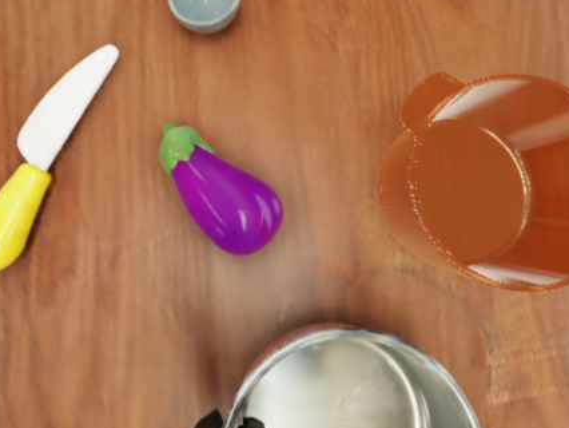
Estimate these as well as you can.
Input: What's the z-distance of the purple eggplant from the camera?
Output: 131 millimeters.
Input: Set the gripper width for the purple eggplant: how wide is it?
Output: 32 millimeters.
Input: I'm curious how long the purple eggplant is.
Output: 70 millimeters.
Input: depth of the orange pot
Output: 153 millimeters.
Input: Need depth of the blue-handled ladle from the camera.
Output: 163 millimeters.
